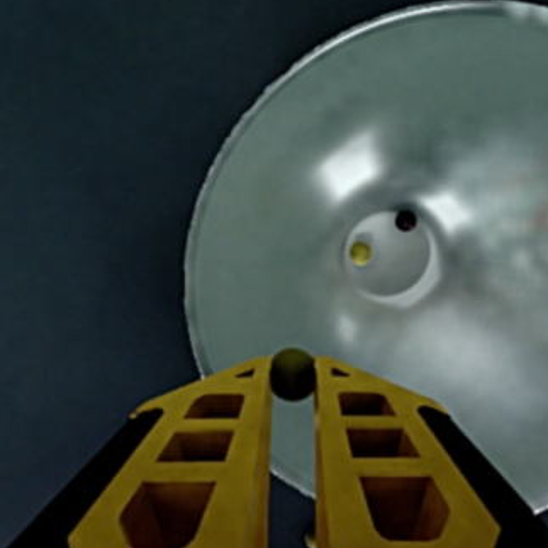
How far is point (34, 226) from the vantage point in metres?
0.221

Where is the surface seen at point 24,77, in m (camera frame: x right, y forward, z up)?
(-0.158, 0.194, 0.129)

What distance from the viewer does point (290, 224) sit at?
0.586ft

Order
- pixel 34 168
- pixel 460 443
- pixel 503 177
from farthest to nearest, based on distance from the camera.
pixel 34 168 > pixel 503 177 > pixel 460 443

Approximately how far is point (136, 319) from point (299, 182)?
6.18 inches

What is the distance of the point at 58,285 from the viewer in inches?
9.11

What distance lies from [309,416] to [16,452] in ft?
0.835

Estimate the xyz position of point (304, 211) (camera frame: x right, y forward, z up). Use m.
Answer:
(0.021, 0.179, 0.041)

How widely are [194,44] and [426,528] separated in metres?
0.236

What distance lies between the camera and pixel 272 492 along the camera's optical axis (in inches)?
10.27

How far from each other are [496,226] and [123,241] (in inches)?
9.70

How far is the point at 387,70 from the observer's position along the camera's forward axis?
0.384 feet

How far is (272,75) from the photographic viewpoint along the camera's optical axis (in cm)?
17.7

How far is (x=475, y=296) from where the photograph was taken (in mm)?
185

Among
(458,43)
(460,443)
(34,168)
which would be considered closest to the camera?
(460,443)

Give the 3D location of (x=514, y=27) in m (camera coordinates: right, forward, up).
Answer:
(0.088, 0.090, 0.089)

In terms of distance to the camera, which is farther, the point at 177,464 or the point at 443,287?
the point at 443,287

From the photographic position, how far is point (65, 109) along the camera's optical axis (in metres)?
0.197

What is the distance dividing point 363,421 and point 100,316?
8.90 inches

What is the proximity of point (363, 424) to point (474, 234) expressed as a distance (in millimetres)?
176

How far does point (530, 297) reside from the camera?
0.164m

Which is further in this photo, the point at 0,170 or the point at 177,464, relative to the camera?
the point at 0,170

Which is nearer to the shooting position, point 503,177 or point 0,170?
point 503,177
